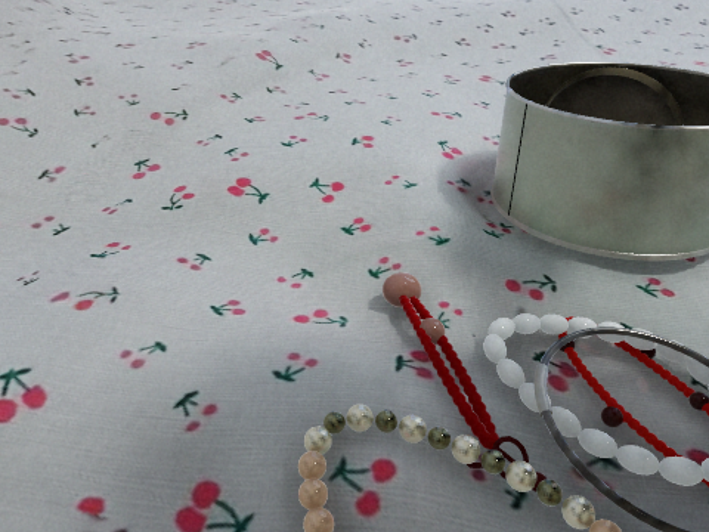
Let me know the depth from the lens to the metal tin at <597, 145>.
19.5cm
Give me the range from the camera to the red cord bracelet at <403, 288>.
18.4cm
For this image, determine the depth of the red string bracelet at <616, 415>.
15.3cm
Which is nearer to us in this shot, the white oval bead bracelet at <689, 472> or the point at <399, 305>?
the white oval bead bracelet at <689, 472>
